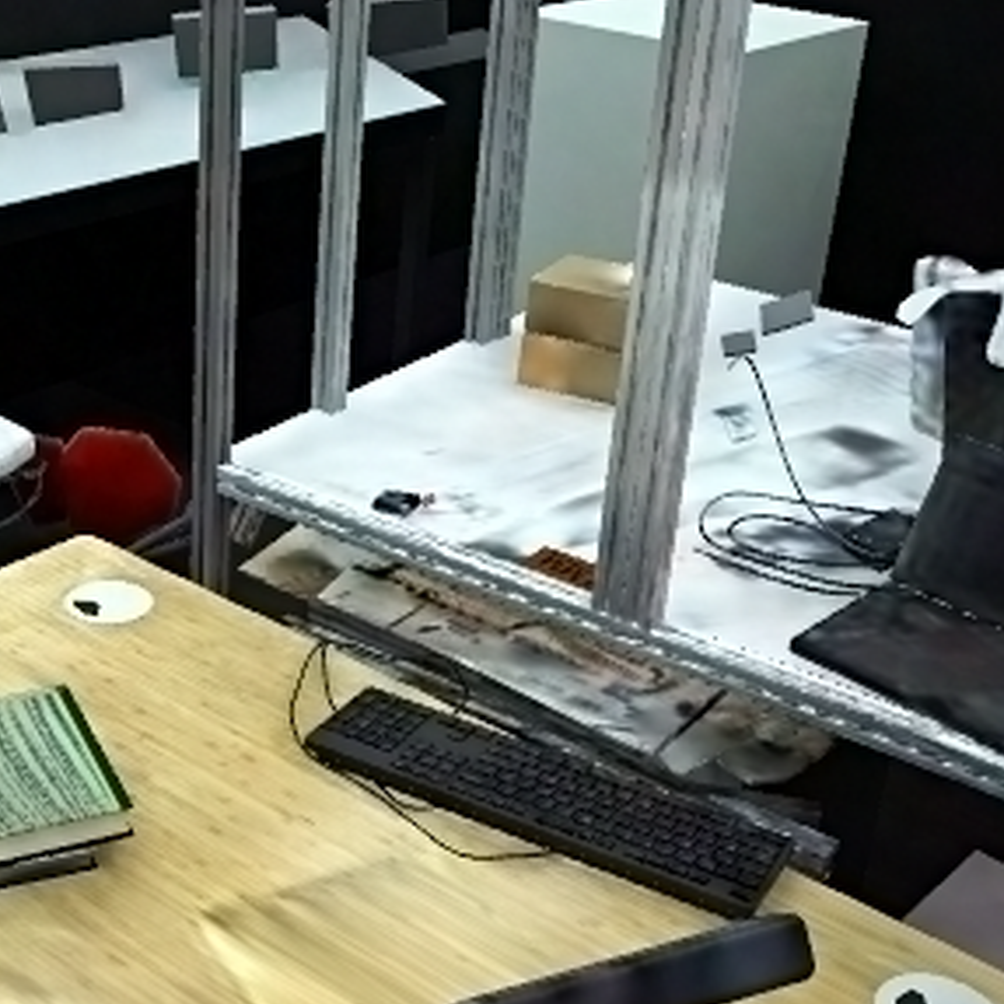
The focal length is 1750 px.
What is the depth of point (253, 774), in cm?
160.2
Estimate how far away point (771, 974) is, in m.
0.773
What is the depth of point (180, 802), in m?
1.557
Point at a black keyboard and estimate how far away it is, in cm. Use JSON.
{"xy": [369, 746], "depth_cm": 162.0}
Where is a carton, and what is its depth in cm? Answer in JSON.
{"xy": [582, 358], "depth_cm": 249.5}
